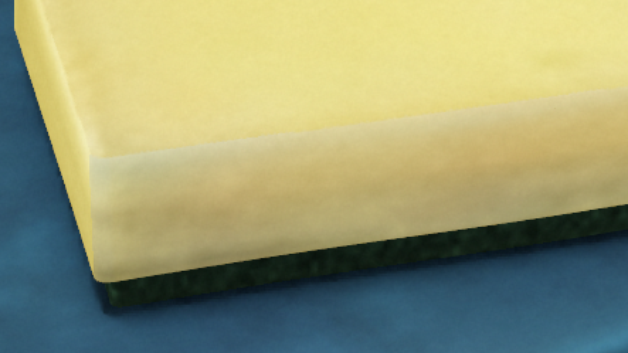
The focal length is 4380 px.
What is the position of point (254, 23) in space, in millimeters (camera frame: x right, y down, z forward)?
(-9, -23, 660)

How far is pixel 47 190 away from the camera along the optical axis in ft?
2.217

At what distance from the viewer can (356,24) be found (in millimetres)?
660

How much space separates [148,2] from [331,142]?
0.042 metres

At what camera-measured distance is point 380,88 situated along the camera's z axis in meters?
0.647

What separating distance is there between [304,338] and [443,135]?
0.119 feet

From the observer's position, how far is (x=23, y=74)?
69.9cm

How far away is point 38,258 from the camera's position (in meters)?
0.663

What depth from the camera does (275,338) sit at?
0.648 metres

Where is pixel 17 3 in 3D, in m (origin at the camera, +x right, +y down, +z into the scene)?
(-0.047, -0.027, 0.690)

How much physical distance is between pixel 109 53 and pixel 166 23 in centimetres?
1.1

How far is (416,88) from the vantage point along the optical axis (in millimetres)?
647

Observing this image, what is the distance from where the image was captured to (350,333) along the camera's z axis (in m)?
0.648

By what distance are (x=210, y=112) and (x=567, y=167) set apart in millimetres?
55
